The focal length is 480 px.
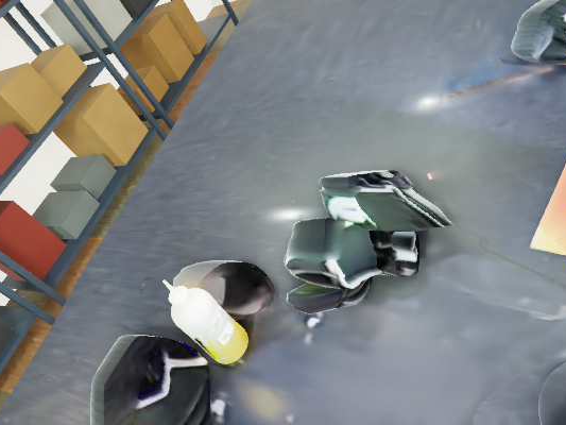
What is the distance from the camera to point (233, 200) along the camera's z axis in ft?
3.276

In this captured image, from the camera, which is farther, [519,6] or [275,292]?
[519,6]

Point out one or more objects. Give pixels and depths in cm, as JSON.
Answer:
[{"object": "glue bottle", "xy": [185, 305], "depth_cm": 66.3}, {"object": "dark shoe", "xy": [338, 266], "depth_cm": 69.1}]

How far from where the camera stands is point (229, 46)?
1501 millimetres

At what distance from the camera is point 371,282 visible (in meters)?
0.727

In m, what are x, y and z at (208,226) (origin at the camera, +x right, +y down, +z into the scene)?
(-0.152, 0.029, 0.976)

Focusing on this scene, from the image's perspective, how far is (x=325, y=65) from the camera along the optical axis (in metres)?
1.190

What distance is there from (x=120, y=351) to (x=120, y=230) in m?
0.388

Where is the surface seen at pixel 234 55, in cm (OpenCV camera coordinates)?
(-14.8, -47.4, 144.3)

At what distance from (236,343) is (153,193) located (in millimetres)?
535

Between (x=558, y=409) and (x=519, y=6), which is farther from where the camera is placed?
(x=519, y=6)

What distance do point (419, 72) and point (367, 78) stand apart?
118 mm

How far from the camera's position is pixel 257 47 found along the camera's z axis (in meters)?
1.414

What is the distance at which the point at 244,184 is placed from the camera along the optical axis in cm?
101.7

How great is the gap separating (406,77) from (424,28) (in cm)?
17.8

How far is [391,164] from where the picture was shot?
0.876 metres

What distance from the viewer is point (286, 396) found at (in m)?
0.677

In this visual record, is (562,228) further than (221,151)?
No
